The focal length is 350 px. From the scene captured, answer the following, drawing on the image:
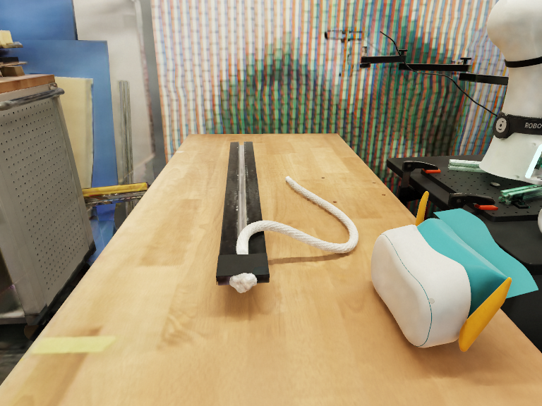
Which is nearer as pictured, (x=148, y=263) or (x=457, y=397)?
(x=457, y=397)

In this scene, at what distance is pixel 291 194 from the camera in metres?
0.837

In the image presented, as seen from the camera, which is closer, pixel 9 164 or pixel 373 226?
pixel 373 226

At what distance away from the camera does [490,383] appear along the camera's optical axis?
369mm

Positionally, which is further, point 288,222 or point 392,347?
point 288,222

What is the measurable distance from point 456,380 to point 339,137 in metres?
1.083

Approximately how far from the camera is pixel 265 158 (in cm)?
110.4

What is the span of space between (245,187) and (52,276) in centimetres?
103.4

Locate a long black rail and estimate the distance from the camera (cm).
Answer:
(239,276), 44.2 cm

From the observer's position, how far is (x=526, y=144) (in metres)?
0.778

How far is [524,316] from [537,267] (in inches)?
5.58

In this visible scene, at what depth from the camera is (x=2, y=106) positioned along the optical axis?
100.5 centimetres

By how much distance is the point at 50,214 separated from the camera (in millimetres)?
1336

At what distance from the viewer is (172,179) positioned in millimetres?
925

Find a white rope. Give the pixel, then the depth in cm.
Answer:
(274,227), 55.1 cm

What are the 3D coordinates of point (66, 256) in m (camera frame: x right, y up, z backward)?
(-0.851, -0.222, -1.448)

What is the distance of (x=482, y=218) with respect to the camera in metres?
0.727

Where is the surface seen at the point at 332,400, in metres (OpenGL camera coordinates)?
(0.061, -0.199, -0.350)

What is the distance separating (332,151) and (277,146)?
19.3cm

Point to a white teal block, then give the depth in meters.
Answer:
(411,271), 0.393 meters
